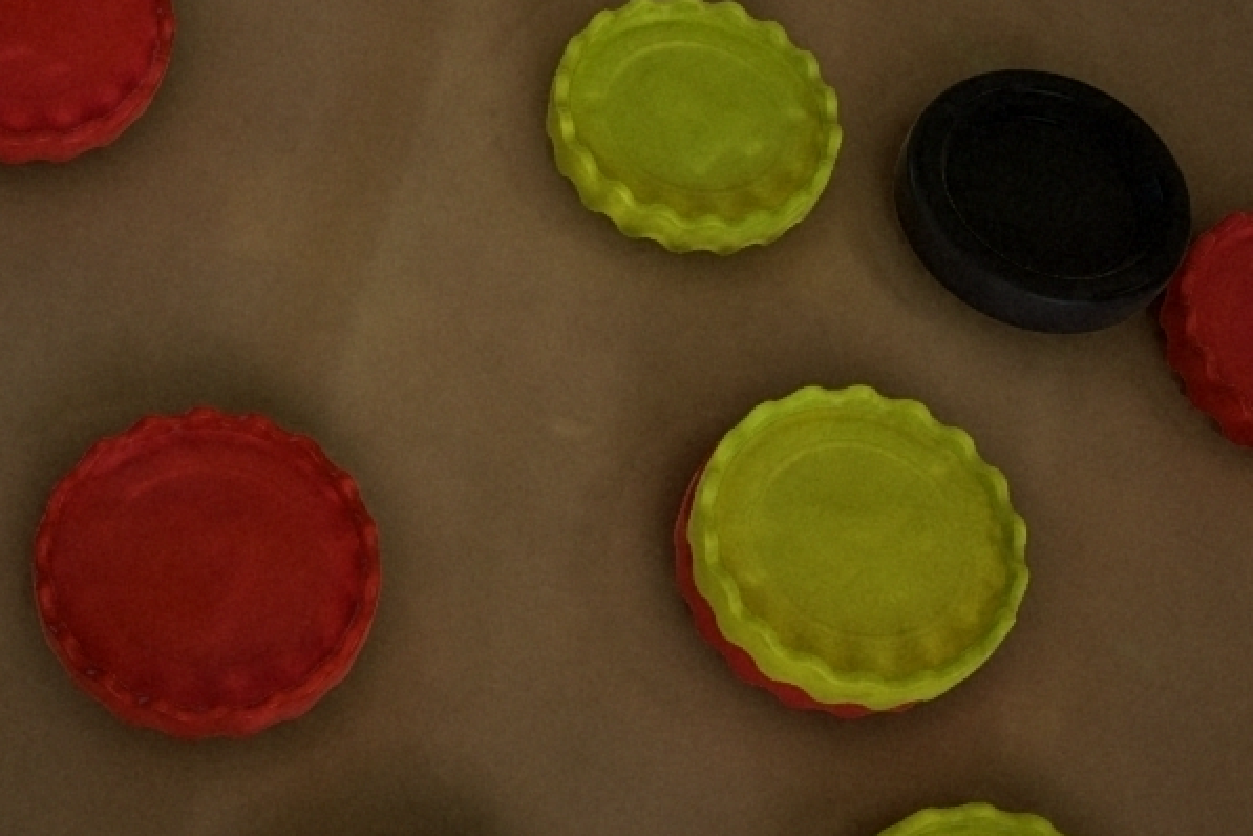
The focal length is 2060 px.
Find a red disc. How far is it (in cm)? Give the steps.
Position in the image: (154, 551)
Opposite edges: (34, 572), (381, 572)
Apparent size = 381 - 34 = 347 px
Physical size: about 3.1 cm
Distance = focal length * physical size / apparent size = 2060 * 3.1 / 347 = 18.4 cm
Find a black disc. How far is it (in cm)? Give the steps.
Position in the image: (1014, 198)
Opposite edges: (907, 134), (1177, 269)
Apparent size = sqrt((1177 - 907)^2 + (269 - 134)^2) = 302 px
Physical size: about 3.2 cm
Distance = focal length * physical size / apparent size = 2060 * 3.2 / 302 = 21.8 cm
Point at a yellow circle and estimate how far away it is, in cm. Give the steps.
Position in the image: (865, 513)
Opposite edges: (713, 454), (1000, 641)
Apparent size = sqrt((1000 - 713)^2 + (641 - 454)^2) = 343 px
Physical size: about 3.1 cm
Distance = focal length * physical size / apparent size = 2060 * 3.1 / 343 = 18.6 cm
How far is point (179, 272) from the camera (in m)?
0.209
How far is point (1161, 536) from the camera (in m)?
0.209
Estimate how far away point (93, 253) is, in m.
0.208
